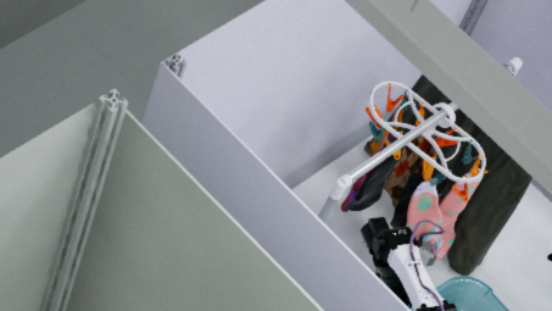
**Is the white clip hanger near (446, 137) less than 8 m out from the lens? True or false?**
true

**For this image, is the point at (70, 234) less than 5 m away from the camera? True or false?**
true

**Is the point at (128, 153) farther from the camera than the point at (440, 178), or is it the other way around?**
point at (440, 178)

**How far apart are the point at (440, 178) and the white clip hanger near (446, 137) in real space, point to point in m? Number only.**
0.09

